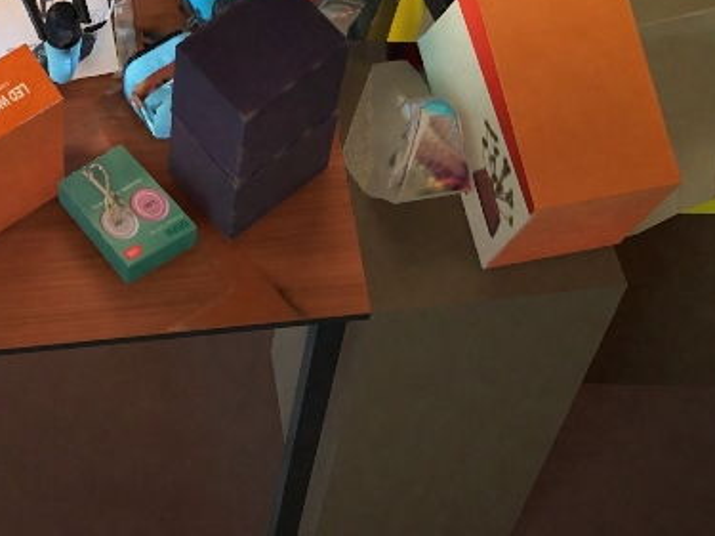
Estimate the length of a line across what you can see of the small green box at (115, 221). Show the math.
Actual size ≈ 9.2 cm
Endpoints: (91, 242), (159, 186)
Apparent size = √((159 - 91)² + (242 - 186)²) = 88 px
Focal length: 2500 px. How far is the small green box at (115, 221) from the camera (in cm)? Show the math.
Distance from the camera = focal length × actual size / apparent size = 2500 × 9.2 / 88 = 261.4 cm
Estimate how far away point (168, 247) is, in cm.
257.7
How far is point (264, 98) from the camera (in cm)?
239.2
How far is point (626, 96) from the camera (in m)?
2.498
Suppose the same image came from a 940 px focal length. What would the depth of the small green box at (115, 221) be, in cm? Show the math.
Distance from the camera = focal length × actual size / apparent size = 940 × 9.2 / 88 = 98.3 cm
